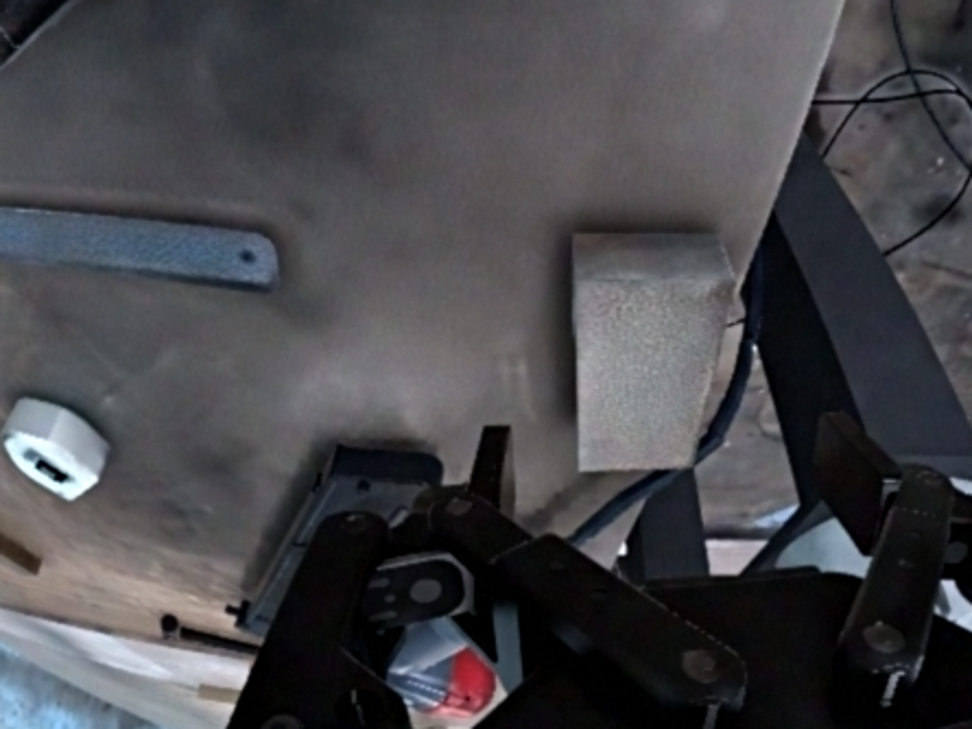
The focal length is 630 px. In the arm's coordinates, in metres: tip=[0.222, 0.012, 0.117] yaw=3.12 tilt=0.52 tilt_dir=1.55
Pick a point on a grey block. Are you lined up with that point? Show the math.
Grey block: pixel (656, 313)
Going straight down, the gripper lands at: (641, 292)
Gap right in the image ≈ 0.006 m
Gap up in the image ≈ -0.010 m
Image right, in the arm's axes = (cos(yaw), sin(yaw)) = (cos(3.12), sin(3.12)) = (-1.000, 0.022)
Image up, in the arm's axes = (-sin(yaw), cos(yaw)) = (-0.022, -1.000)
Move = gap right · image right + gap up · image up = 0.006 · (-1.000, 0.022) + (-0.010) · (-0.022, -1.000) = (-0.006, 0.010) m
Goal = tip + move = (0.222, 0.012) + (-0.006, 0.010) = (0.216, 0.022) m
Length of the move = √((-0.006)² + 0.010²) = 0.012 m
Lined up (within 0.02 m)? 0.012 < 0.02, so yes
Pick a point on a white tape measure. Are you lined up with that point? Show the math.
White tape measure: pixel (60, 437)
Going straight down, the gripper lands at: (641, 292)
Gap right in the image ≈ -0.312 m
Gap up in the image ≈ -0.087 m
Image right, in the arm's axes = (cos(yaw), sin(yaw)) = (cos(3.12), sin(3.12)) = (-1.000, 0.022)
Image up, in the arm's axes = (-sin(yaw), cos(yaw)) = (-0.022, -1.000)
Move = gap right · image right + gap up · image up = -0.312 · (-1.000, 0.022) + (-0.087) · (-0.022, -1.000) = (0.314, 0.080) m
Goal = tip + move = (0.222, 0.012) + (0.314, 0.080) = (0.536, 0.092) m
Length of the move = √(0.314² + 0.080²) = 0.324 m
Lined up (within 0.02 m)? 0.324 ≥ 0.02, so no
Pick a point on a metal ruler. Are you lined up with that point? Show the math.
Metal ruler: pixel (18, 236)
Going straight down, the gripper lands at: (641, 292)
Gap right in the image ≈ -0.259 m
Gap up in the image ≈ 0.036 m
Image right, in the arm's axes = (cos(yaw), sin(yaw)) = (cos(3.12), sin(3.12)) = (-1.000, 0.022)
Image up, in the arm's axes = (-sin(yaw), cos(yaw)) = (-0.022, -1.000)
Move = gap right · image right + gap up · image up = -0.259 · (-1.000, 0.022) + 0.036 · (-0.022, -1.000) = (0.258, -0.042) m
Goal = tip + move = (0.222, 0.012) + (0.258, -0.042) = (0.480, -0.030) m
Length of the move = √(0.258² + (-0.042)²) = 0.261 m
Lined up (within 0.02 m)? 0.261 ≥ 0.02, so no
